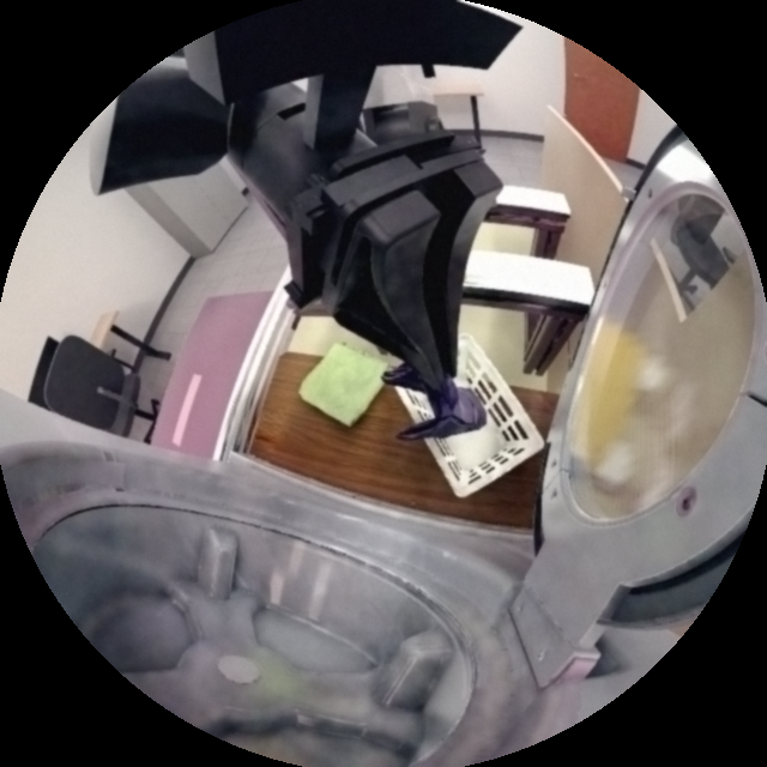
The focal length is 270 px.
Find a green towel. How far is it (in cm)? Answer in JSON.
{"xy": [351, 382], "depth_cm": 36.3}
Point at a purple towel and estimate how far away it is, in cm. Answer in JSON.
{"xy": [446, 408], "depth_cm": 16.9}
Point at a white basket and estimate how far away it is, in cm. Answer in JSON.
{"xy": [479, 448], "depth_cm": 29.6}
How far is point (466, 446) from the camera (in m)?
0.301
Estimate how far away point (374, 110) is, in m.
0.181
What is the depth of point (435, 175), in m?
0.061
